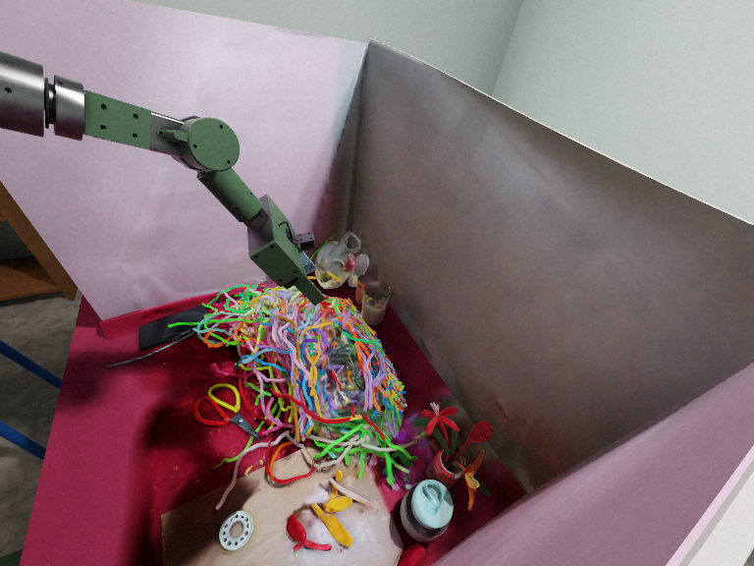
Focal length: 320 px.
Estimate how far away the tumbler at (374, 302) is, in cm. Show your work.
Real size ~ 12.4 cm
Edge pixels: (373, 325), (377, 280)
Size in the image = sqrt((377 - 373)**2 + (325 - 280)**2) = 45 px
Distance from the camera = focal length * real size / size in the image = 320 * 12.4 / 45 = 88.2 cm
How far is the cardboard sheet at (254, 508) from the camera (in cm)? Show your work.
Real size ~ 37.0 cm
Edge pixels: (174, 508), (388, 508)
Size in the image = 388 - 174 = 214 px
Distance from the camera = focal length * real size / size in the image = 320 * 37.0 / 214 = 55.3 cm
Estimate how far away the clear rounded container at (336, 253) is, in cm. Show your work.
Real size ~ 17.5 cm
Edge pixels: (323, 287), (346, 231)
Size in the image = sqrt((346 - 323)**2 + (287 - 231)**2) = 61 px
Distance from the camera = focal length * real size / size in the image = 320 * 17.5 / 61 = 91.8 cm
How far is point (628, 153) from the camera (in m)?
1.593
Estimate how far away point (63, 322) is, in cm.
160.7
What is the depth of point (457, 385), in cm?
74.6
